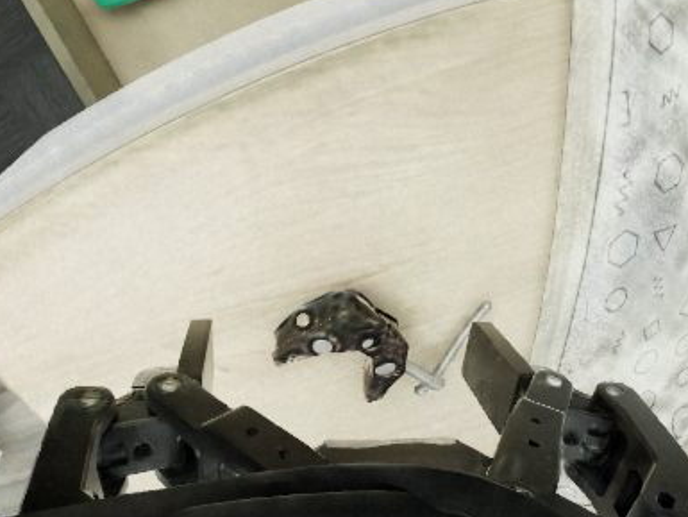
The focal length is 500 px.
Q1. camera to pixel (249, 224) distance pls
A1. 22.2 centimetres

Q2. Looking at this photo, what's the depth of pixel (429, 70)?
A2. 19.7 centimetres

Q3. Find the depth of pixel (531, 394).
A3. 11.7 centimetres

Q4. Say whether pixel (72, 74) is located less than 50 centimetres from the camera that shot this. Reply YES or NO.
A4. YES

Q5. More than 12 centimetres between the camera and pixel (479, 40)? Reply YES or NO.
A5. YES

